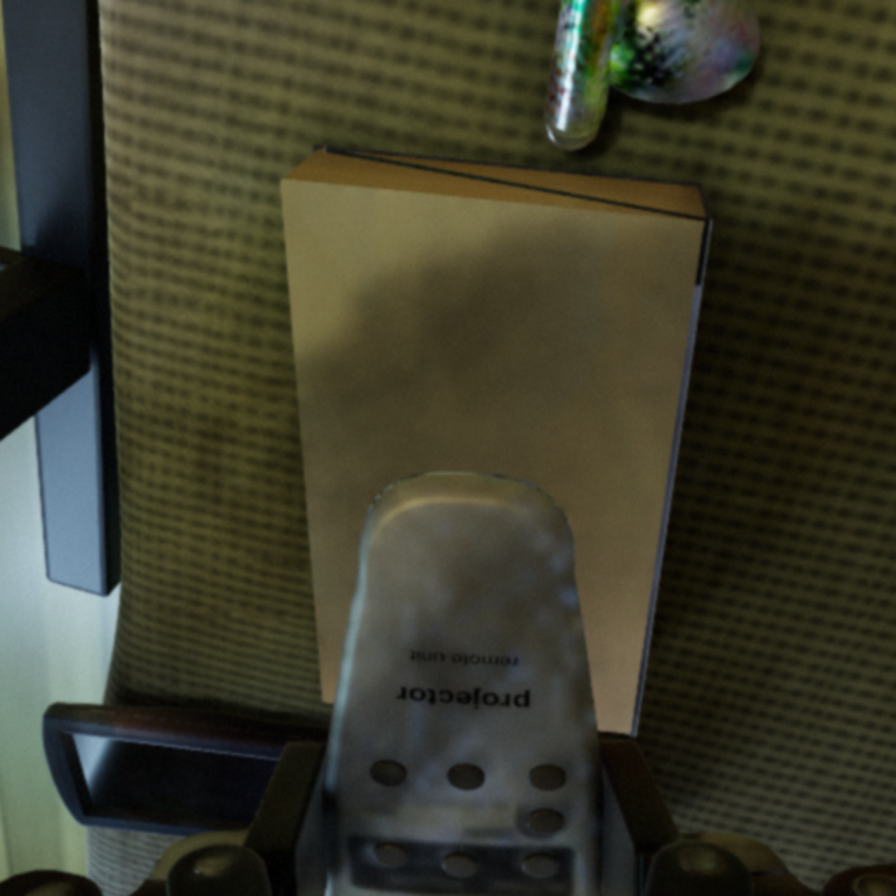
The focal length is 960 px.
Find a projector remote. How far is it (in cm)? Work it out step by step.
Position in the image: (467, 813)
Edge pixels: (328, 740), (598, 740)
Apparent size = 598 - 328 = 270 px
True size ≈ 4.0 cm
Distance = focal length · true size / apparent size = 960 · 4.0 / 270 = 14.2 cm
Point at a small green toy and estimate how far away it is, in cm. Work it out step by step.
Position in the image: (613, 40)
Edge pixels: (554, 43), (748, 73)
Apparent size = √((748 - 554)² + (73 - 43)²) = 196 px
True size ≈ 4.6 cm
Distance = focal length · true size / apparent size = 960 · 4.6 / 196 = 22.5 cm
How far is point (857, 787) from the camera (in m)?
0.36
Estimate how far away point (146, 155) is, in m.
0.27
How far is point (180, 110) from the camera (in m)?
0.27
